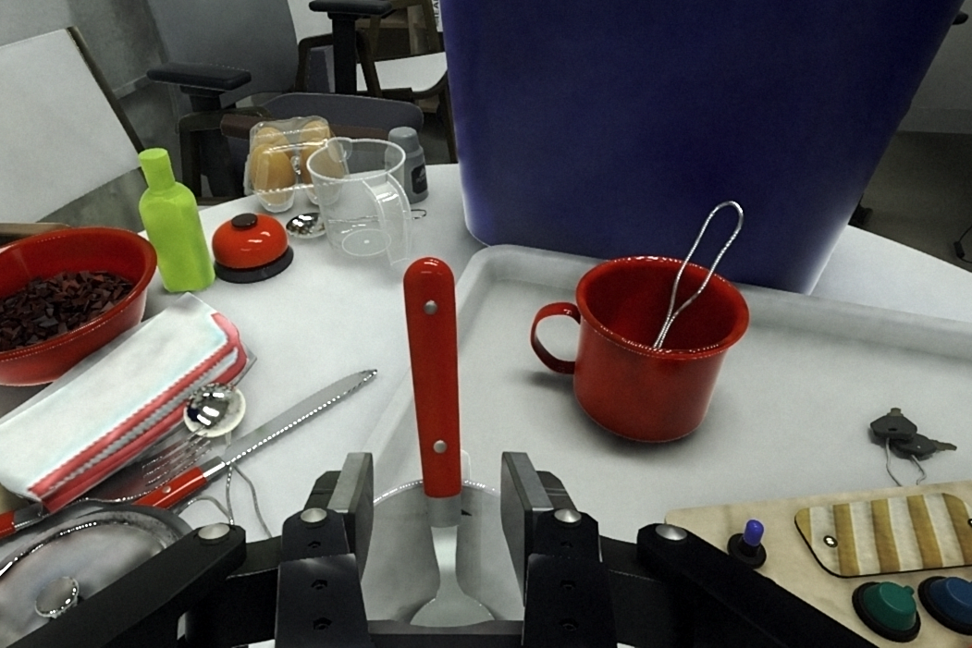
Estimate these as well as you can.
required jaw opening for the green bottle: 0.04 metres.
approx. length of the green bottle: 0.12 metres.
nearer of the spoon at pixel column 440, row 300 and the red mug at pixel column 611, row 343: The spoon.
